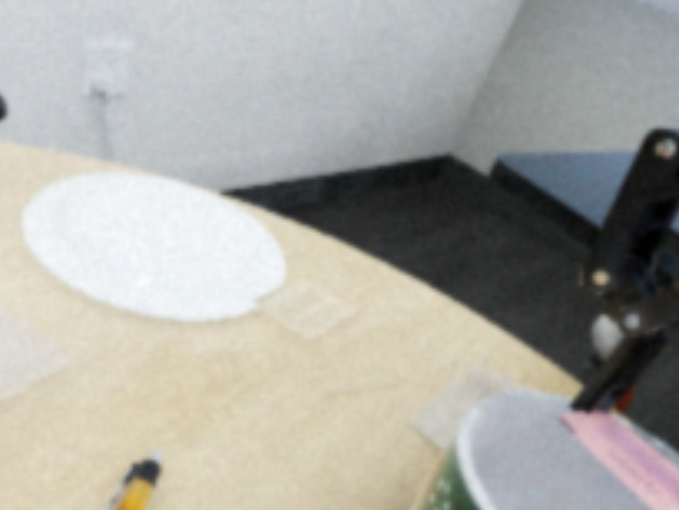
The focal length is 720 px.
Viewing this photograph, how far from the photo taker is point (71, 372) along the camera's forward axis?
362 mm

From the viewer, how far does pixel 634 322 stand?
0.941 feet

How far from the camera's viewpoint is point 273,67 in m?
1.940

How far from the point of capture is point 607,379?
297mm

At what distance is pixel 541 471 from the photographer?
0.357 meters

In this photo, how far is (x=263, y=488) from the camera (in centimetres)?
34.5

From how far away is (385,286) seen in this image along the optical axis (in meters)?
0.565

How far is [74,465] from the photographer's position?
311 mm

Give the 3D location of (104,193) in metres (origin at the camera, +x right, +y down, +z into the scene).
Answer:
(-0.176, -0.043, 0.512)
